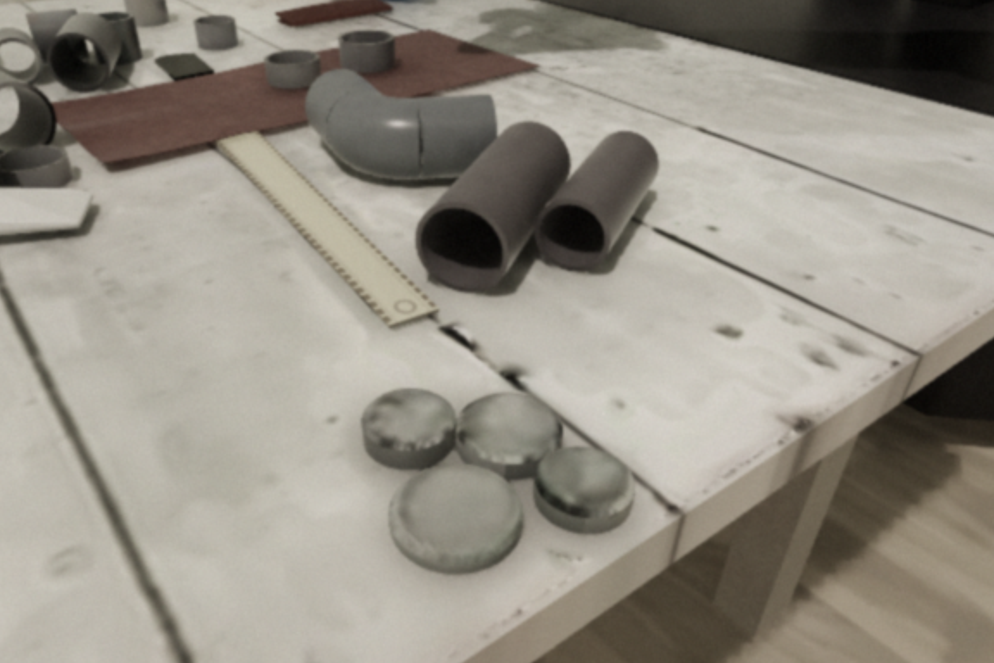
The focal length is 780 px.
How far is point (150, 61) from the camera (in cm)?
43.3
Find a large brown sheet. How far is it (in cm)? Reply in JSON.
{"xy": [232, 94], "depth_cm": 38.2}
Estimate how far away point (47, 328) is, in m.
0.22
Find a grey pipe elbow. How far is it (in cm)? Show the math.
Location: (465, 132)
Opposite edges: (390, 177), (404, 98)
Size in the image = sqrt((404 - 390)^2 + (177 - 98)^2) = 80 px
True size ≈ 2.9 cm
Distance = focal length * true size / size in the image = 780 * 2.9 / 80 = 28.3 cm
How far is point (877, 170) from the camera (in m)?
0.31
